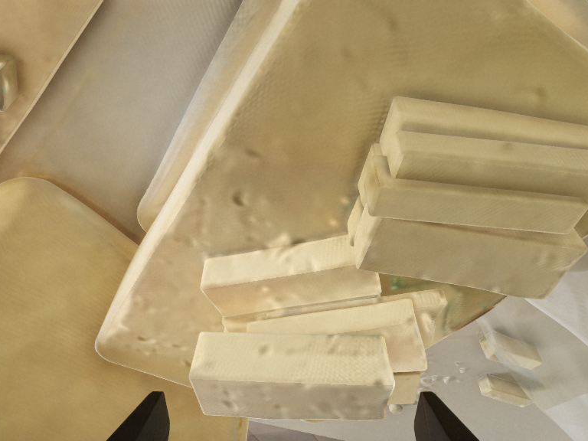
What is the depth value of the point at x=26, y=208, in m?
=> 0.188 meters from the camera.
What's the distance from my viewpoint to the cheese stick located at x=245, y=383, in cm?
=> Roughly 10.6 centimeters from the viewpoint.
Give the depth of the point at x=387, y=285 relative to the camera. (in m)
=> The camera is 0.137 meters from the point at x=387, y=285.
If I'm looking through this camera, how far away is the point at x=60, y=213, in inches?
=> Around 7.9 inches.
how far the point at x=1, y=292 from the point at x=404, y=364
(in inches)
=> Somewhere around 5.8 inches.
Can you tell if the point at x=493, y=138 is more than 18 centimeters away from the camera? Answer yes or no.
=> No.
